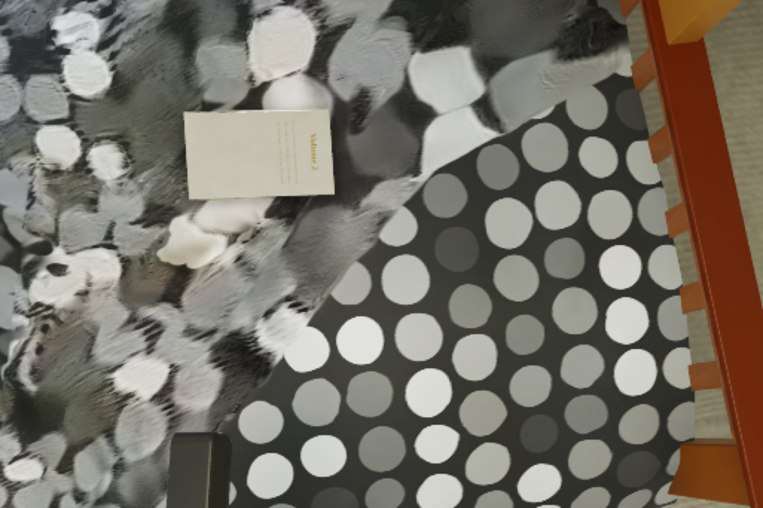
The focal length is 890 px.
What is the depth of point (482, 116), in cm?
112.4
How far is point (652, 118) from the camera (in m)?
1.972
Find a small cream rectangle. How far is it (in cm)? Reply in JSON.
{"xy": [278, 161], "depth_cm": 108.2}
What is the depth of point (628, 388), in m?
1.160
